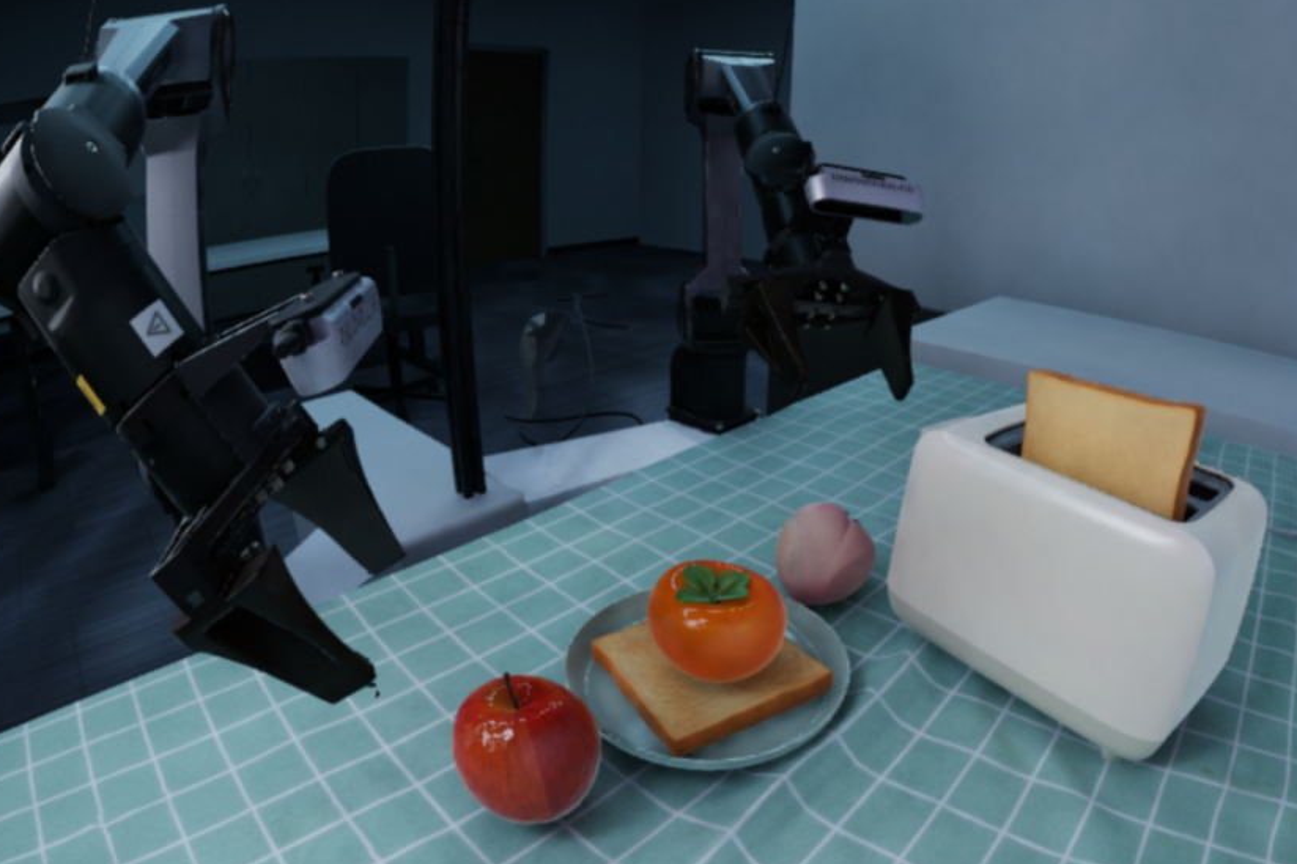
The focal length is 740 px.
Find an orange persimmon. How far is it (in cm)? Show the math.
Location: (712, 611)
Edge pixels: (647, 610), (785, 633)
Span in the image = √((785 - 647)² + (633 - 610)²) = 140 px
Actual span ≈ 8.2 cm
Distance from the camera = focal length · actual span / span in the image = 740 · 8.2 / 140 = 43.3 cm
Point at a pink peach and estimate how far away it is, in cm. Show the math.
Location: (827, 573)
Edge pixels: (777, 575), (867, 531)
Span in the image = √((867 - 777)² + (575 - 531)²) = 100 px
Actual span ≈ 7.4 cm
Distance from the camera = focal length · actual span / span in the image = 740 · 7.4 / 100 = 54.8 cm
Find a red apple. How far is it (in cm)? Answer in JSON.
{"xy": [506, 743], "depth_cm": 30.7}
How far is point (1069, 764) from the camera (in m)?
0.379
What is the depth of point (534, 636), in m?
0.492
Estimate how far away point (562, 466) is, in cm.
90.0
